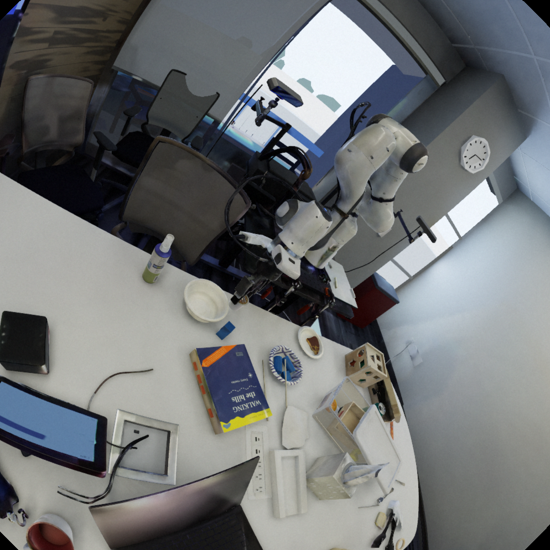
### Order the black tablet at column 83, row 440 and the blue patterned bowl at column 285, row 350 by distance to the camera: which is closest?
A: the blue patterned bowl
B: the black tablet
B: the black tablet

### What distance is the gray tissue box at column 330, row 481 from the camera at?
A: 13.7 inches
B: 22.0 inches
B: 22.0 inches

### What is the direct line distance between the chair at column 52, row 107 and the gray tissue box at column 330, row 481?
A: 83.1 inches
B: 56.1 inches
A: 83.1 inches

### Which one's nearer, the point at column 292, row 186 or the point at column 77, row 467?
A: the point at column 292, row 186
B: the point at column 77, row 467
B: the point at column 77, row 467

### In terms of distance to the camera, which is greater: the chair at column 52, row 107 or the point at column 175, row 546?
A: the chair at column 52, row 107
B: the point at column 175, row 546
A: the chair at column 52, row 107

